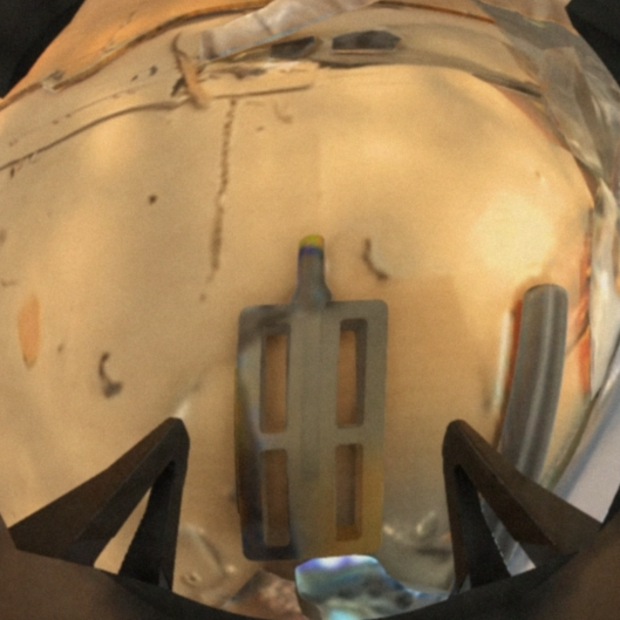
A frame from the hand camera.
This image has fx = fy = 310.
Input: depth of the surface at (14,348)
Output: That's 14.4 centimeters.
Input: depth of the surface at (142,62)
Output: That's 19.9 centimeters.
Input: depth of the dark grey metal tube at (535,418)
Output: That's 11.4 centimeters.
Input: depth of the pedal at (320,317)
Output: That's 12.3 centimeters.
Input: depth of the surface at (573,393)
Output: That's 13.8 centimeters.
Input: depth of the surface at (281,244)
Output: That's 15.7 centimeters.
